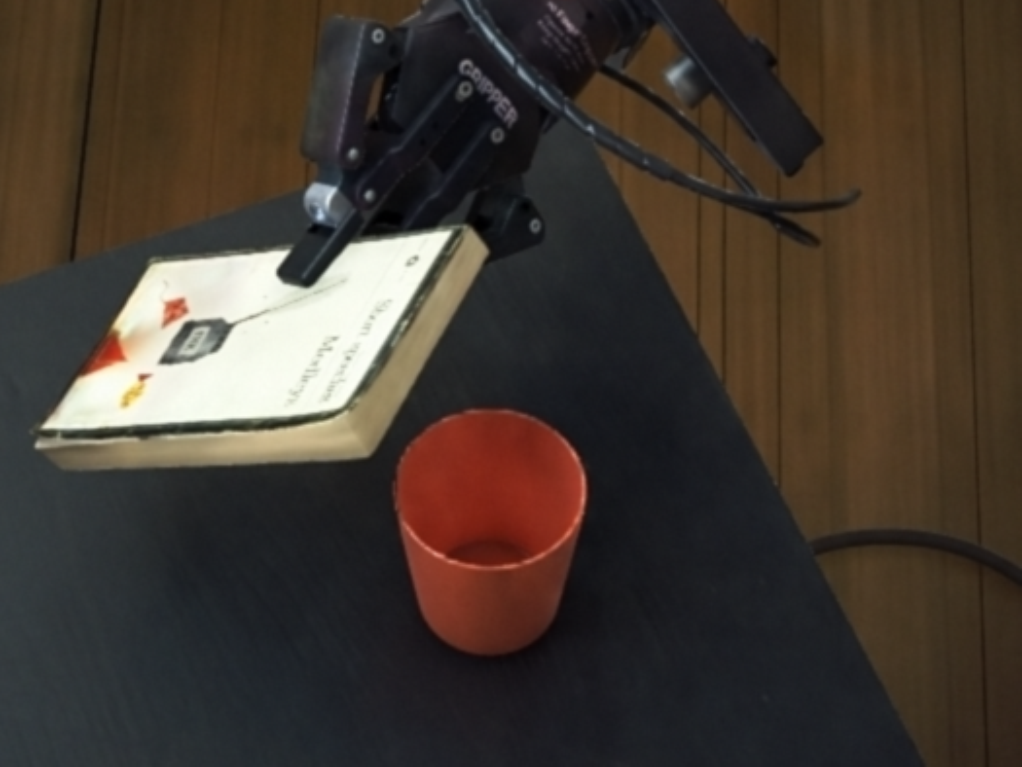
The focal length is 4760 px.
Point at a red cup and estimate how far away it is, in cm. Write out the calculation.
Pixel: (499, 569)
Edge pixels: (489, 408), (489, 653)
Apparent span = 653 − 408 = 245 px
True span ≈ 10.0 cm
Depth = focal length × true span / apparent span = 4760 × 10.0 / 245 = 194.3 cm
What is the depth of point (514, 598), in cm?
188.5
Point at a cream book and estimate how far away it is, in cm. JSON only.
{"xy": [259, 368], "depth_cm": 185.3}
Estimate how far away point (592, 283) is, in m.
2.046
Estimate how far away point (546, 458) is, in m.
1.912
